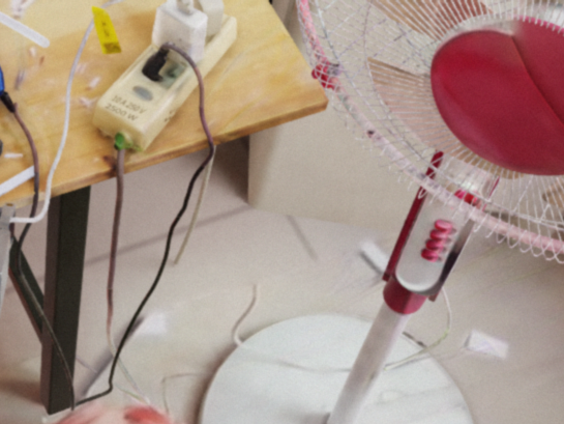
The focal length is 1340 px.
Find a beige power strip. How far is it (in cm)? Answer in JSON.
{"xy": [162, 88], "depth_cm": 120.0}
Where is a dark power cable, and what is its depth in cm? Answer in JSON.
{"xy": [90, 398], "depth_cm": 155.0}
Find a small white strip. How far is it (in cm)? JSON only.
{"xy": [28, 172], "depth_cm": 116.9}
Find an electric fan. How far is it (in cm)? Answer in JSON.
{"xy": [494, 115], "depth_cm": 98.3}
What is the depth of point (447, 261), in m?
1.385
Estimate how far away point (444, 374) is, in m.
1.916
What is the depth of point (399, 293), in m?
1.491
